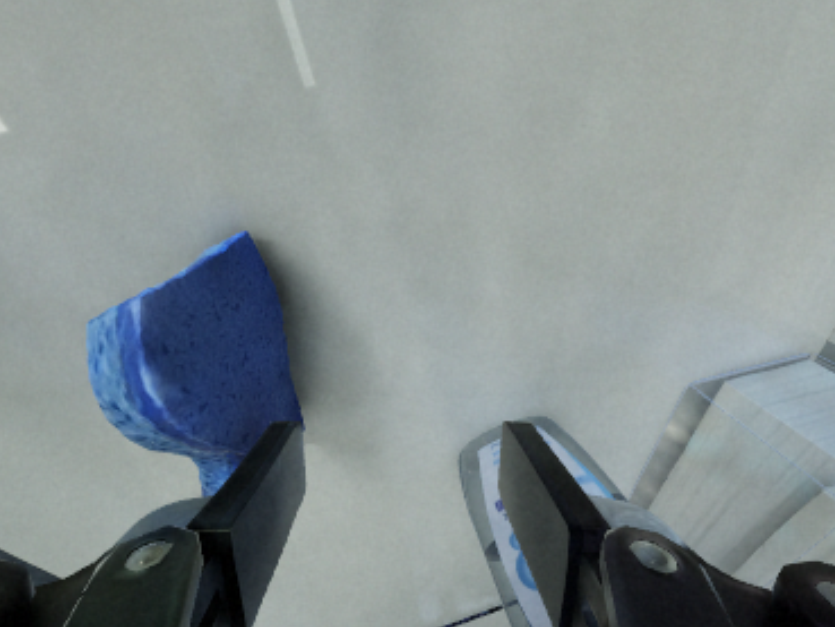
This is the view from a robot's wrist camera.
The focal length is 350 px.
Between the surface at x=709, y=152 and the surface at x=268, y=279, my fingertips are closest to the surface at x=268, y=279.
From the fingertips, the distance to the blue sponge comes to six centimetres.
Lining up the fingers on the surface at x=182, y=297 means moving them six centimetres left and four centimetres up.
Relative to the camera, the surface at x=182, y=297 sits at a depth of ten centimetres.
